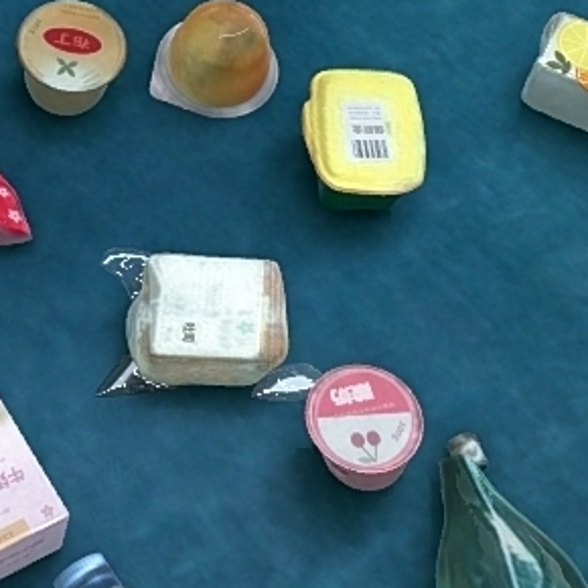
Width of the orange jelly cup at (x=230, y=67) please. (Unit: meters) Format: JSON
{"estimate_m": 0.09}
